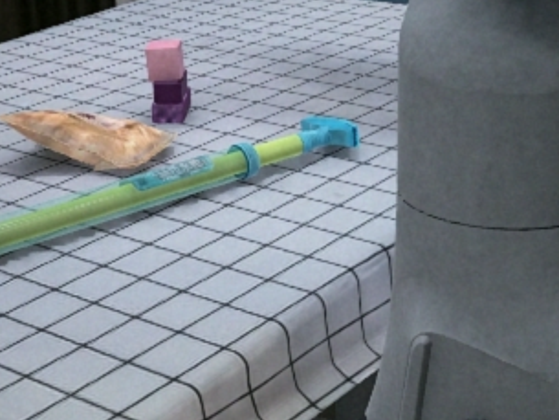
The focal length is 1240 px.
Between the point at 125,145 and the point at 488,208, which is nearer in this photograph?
the point at 488,208

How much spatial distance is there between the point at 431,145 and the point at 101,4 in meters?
1.350

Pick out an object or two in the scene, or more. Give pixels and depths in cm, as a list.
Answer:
- pink cube (171, 57): 120.0 cm
- tan snack bag (77, 140): 108.0 cm
- green tube toy (103, 200): 95.8 cm

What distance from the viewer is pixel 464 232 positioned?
58.7cm

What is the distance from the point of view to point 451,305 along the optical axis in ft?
1.970

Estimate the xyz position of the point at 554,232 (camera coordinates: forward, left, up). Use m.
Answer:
(0.581, -0.130, -0.010)

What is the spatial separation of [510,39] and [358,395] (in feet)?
4.013

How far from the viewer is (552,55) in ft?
1.821

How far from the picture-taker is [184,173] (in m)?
1.004

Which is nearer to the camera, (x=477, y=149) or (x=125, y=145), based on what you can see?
(x=477, y=149)

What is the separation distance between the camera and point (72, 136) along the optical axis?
1.081 m

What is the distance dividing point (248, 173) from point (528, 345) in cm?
49.3

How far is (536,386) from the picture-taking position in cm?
58.3

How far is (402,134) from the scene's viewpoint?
607mm

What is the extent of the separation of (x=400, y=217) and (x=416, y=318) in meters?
0.052

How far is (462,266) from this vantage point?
0.593 m

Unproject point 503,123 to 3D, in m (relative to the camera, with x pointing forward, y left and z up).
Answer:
(0.561, -0.102, 0.039)

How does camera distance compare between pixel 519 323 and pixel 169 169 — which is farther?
pixel 169 169
